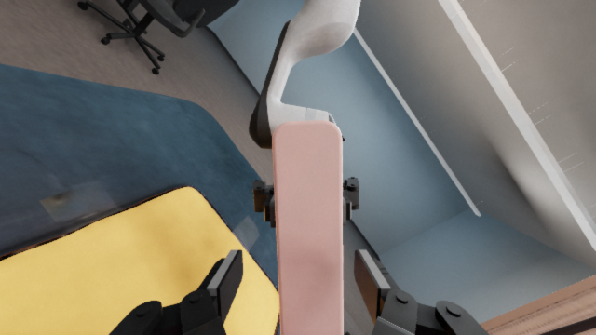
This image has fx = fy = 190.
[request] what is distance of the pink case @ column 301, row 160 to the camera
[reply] Approximately 13.6 cm
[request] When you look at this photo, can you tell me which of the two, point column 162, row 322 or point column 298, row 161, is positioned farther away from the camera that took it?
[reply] Point column 298, row 161
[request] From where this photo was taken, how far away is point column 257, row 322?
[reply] Approximately 29.5 cm
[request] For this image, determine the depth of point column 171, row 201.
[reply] Approximately 29.6 cm
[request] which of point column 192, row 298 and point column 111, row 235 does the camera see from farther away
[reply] Point column 111, row 235
